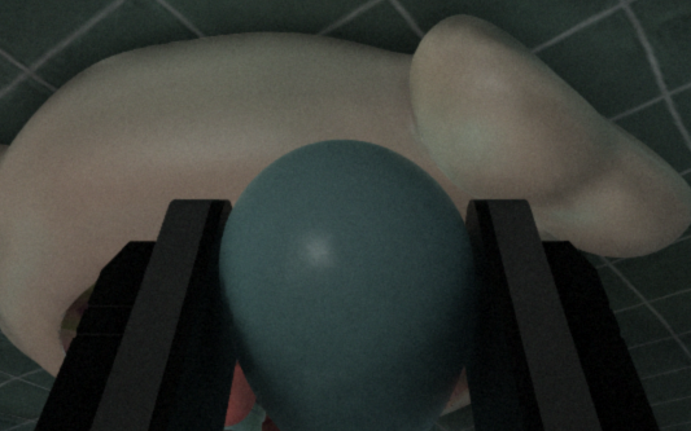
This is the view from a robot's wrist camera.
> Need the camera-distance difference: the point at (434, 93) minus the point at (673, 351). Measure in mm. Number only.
-187
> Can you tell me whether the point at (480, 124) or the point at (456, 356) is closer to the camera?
point at (456, 356)
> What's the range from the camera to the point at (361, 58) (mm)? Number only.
182
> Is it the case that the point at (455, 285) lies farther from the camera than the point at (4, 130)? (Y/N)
N.
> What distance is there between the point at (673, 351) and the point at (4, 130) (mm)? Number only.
302
